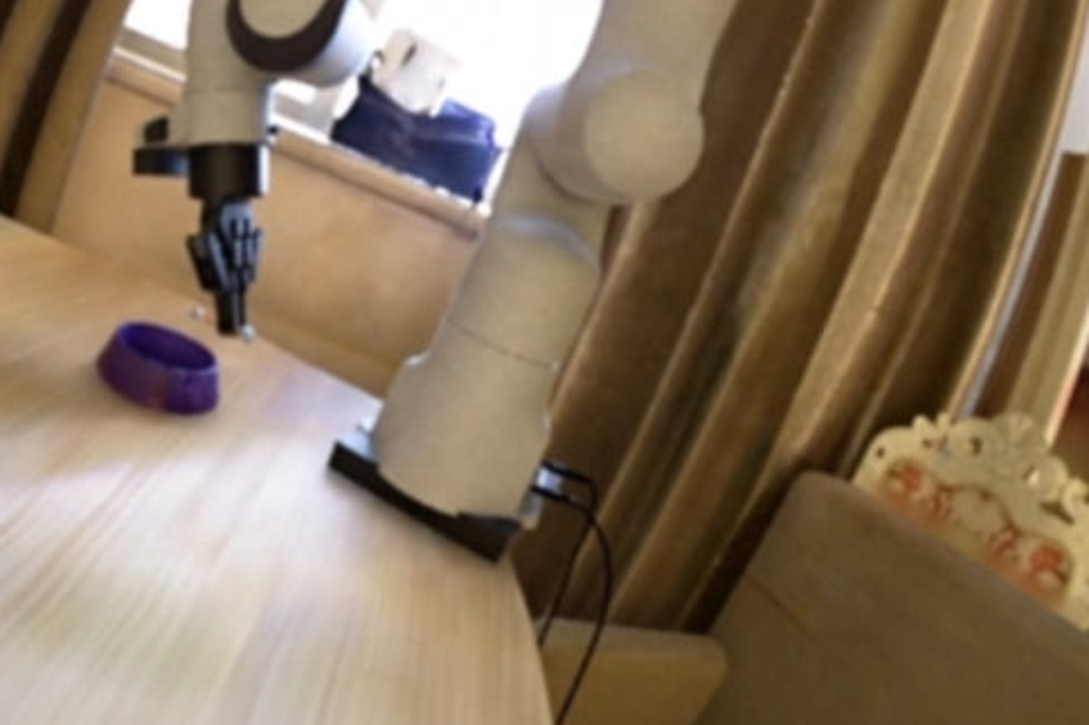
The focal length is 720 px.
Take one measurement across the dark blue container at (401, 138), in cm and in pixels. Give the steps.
Physical size ≈ 25.3 cm
Edge pixels: (349, 101), (497, 165)
Size in the image = √((497 − 349)² + (165 − 101)²) = 161 px
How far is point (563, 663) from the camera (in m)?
0.710
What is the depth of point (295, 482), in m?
0.531
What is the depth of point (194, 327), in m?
0.744
